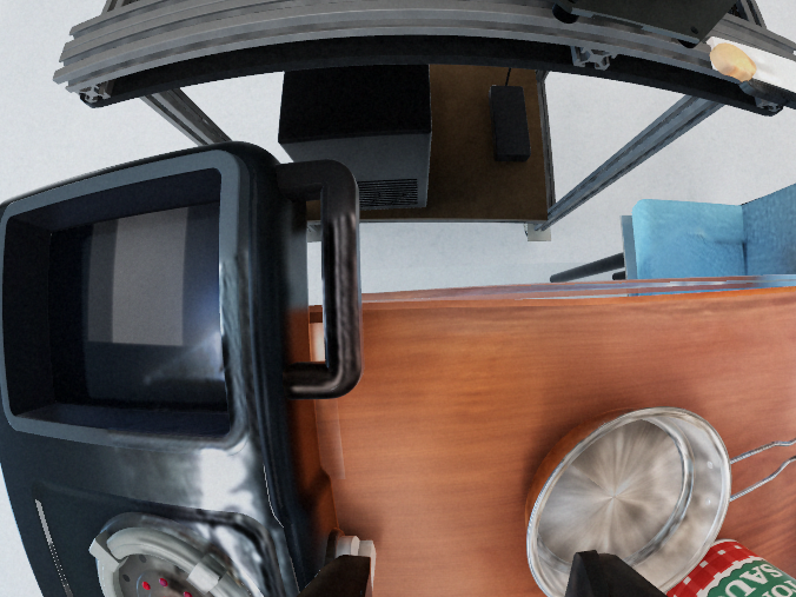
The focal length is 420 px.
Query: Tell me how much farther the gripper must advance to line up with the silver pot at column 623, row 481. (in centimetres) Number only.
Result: 7.5
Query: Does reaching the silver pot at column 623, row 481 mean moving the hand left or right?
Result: right
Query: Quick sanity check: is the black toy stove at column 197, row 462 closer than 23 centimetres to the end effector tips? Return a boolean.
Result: True
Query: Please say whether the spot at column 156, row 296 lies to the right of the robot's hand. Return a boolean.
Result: False
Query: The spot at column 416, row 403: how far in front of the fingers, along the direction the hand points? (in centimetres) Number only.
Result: 7.1
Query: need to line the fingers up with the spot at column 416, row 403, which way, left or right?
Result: left
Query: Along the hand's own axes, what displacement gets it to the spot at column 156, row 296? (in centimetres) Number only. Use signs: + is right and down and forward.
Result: [-13.1, -8.3, 5.2]
